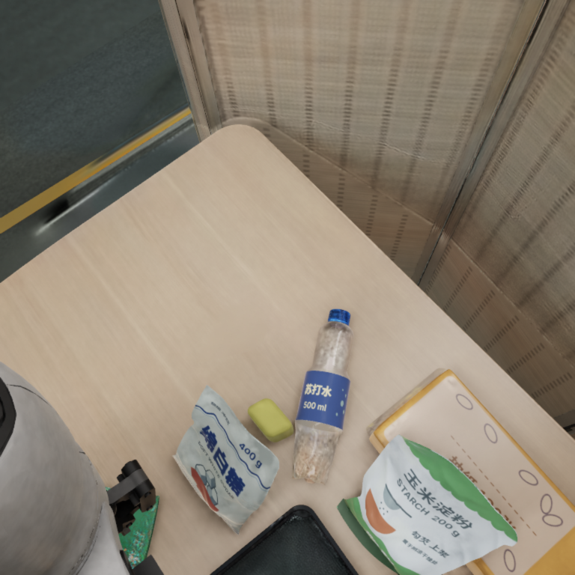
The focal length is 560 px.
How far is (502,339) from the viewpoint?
49.01 inches

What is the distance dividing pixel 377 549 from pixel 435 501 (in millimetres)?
141

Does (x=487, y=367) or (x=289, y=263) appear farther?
(x=289, y=263)

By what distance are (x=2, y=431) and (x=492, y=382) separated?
2.303ft

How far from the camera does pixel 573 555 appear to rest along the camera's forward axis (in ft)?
2.00

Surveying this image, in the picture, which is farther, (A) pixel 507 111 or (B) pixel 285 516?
(A) pixel 507 111

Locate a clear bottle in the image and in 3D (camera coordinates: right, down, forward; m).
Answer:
[323,433], at (0.045, 0.179, 0.691)

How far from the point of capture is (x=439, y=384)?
688mm

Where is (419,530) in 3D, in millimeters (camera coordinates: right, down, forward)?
(147, 270, 624)

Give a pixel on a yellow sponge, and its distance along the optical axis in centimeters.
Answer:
(272, 427), 68.6 centimeters

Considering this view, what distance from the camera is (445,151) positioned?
1.00 metres

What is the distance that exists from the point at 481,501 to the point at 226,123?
74.6 centimetres

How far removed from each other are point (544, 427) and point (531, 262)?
0.36 metres

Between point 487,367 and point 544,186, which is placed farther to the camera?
point 544,186

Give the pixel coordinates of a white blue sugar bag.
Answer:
(221,439)

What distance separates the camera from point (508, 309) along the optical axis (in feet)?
3.79

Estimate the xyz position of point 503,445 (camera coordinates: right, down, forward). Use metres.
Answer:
(0.253, 0.184, 0.656)

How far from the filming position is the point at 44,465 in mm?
182

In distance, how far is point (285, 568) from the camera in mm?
687

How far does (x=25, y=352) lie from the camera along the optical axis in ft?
2.66
